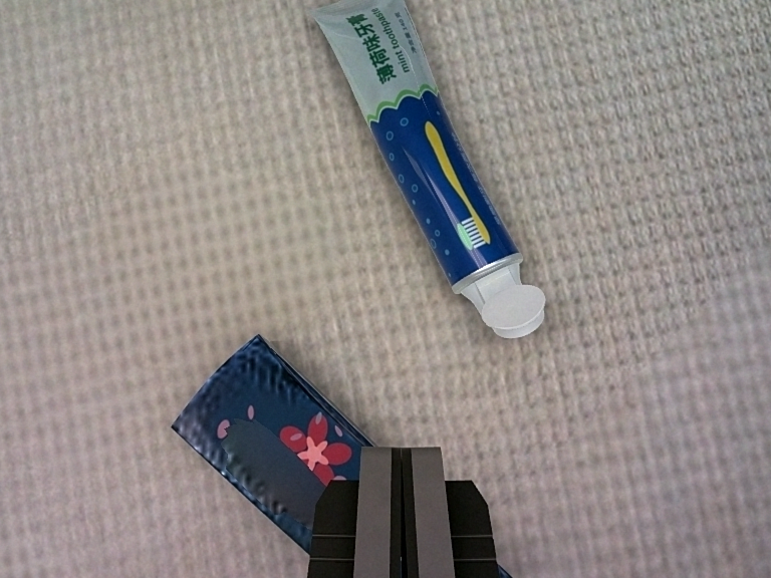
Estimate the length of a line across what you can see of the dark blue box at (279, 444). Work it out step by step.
Physical span: about 5.8 cm
Edges: (237, 489), (325, 395)
Apparent span = sqrt((325 - 237)^2 + (489 - 395)^2) = 129 px
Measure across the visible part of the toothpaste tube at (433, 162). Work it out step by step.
Physical span: about 3.8 cm
Edges: (396, 182), (463, 148)
Apparent span = sqrt((463 - 396)^2 + (182 - 148)^2) = 75 px
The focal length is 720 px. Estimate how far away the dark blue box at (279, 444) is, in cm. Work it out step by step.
Distance = focal length * physical span / apparent span = 720 * 5.8 / 129 = 32.4 cm
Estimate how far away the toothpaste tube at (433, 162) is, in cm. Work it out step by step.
Distance = focal length * physical span / apparent span = 720 * 3.8 / 75 = 36.5 cm
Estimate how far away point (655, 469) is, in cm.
36.5
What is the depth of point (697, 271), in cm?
37.5
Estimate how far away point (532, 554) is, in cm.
36.1
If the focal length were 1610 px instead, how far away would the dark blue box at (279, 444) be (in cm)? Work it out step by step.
Distance = focal length * physical span / apparent span = 1610 * 5.8 / 129 = 72.4 cm
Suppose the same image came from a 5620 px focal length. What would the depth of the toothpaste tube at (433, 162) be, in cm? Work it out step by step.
Distance = focal length * physical span / apparent span = 5620 * 3.8 / 75 = 284.7 cm
